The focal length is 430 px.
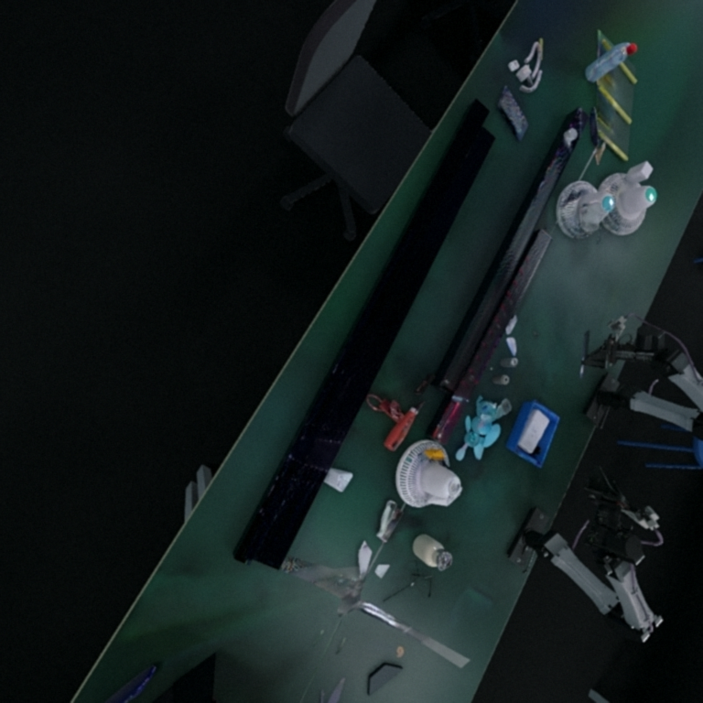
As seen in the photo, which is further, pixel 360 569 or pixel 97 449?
pixel 97 449

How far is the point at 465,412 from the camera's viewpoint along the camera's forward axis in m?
1.510

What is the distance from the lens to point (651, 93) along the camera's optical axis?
1.924m

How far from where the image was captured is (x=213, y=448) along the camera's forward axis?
6.310 ft

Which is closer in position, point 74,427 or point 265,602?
point 265,602

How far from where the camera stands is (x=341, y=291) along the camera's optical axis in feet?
4.492

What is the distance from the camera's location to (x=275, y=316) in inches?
80.53

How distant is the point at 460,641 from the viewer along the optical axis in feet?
4.802

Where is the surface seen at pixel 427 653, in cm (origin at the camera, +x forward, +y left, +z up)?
(141.7, -24.8, -99.1)

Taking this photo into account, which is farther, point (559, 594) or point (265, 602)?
point (559, 594)

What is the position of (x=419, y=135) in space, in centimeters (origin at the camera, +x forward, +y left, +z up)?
(183.3, -29.0, 91.6)

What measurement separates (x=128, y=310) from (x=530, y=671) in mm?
2882

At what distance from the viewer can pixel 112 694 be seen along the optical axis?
1.102m

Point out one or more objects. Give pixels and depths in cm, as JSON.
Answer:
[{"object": "long black strip", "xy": [383, 343], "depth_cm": 135.9}, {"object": "white desk fan", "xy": [631, 213], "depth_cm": 176.2}, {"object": "blue plastic basket", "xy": [548, 435], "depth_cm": 158.0}]

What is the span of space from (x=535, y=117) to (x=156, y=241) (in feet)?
5.360

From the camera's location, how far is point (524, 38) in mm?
1679

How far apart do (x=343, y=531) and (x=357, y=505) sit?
0.283 feet

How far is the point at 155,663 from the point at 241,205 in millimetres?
1740
